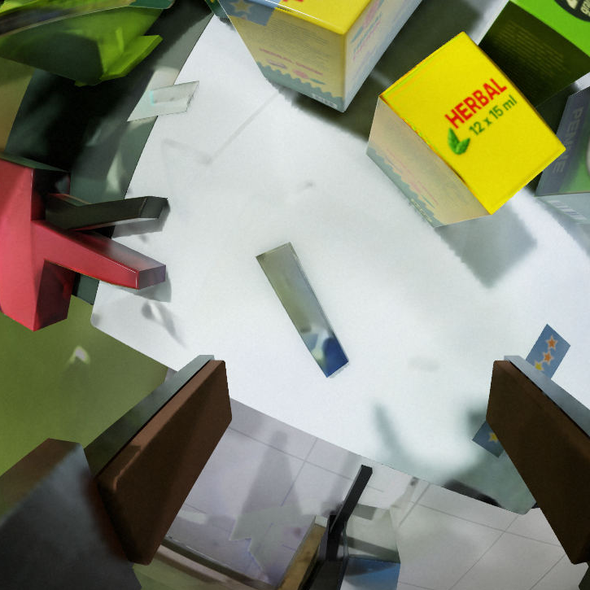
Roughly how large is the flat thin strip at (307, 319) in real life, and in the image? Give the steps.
Real span ~ 9.5 cm
Opposite edges: (272, 249), (334, 372)
Apparent span = sqrt((334 - 272)**2 + (372 - 249)**2) = 138 px
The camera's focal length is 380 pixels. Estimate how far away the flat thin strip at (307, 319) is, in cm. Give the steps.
Depth = focal length * real span / apparent span = 380 * 9.5 / 138 = 26.2 cm
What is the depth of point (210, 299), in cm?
26.4
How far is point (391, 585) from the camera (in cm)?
100.7
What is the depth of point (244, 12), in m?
0.122
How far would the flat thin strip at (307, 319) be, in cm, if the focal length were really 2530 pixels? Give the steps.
Depth = focal length * real span / apparent span = 2530 * 9.5 / 138 = 174.2 cm
